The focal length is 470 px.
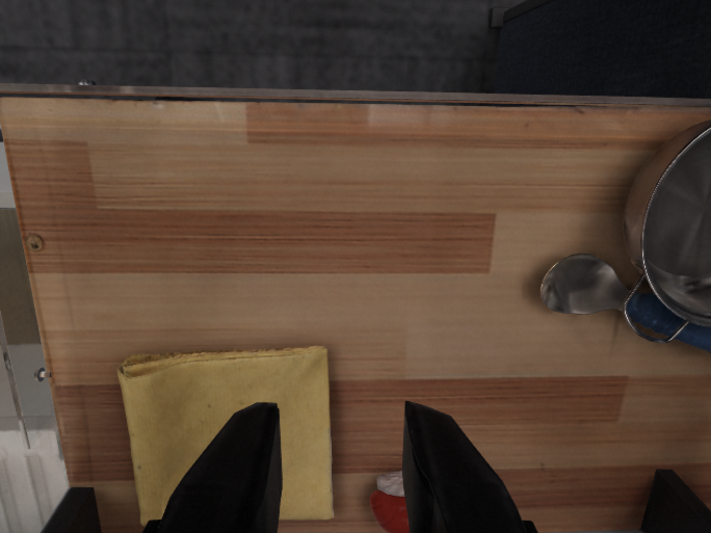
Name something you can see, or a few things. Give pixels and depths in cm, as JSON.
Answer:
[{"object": "blue handled spoon", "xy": [578, 280], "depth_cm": 24.0}]

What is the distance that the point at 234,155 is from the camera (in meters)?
0.21

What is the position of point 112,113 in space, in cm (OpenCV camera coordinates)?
(-10.4, -6.6, 19.8)

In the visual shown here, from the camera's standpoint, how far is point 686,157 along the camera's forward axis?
224 mm

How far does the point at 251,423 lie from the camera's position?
0.12 metres

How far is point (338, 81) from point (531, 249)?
61.4cm

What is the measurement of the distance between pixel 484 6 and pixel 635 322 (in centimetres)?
66.4

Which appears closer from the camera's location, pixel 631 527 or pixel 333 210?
pixel 333 210

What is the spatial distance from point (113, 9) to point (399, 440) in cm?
76.4

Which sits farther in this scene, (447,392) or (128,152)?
(447,392)

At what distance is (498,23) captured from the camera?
2.416ft

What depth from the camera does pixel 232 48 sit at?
732 mm

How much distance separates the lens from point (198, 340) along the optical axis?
235mm

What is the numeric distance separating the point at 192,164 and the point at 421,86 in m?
0.65

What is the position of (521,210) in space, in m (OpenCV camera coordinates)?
(0.079, -0.027, 0.227)

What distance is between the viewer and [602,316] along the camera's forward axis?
249 millimetres

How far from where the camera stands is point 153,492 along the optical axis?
25.1 centimetres

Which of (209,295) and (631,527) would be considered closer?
(209,295)
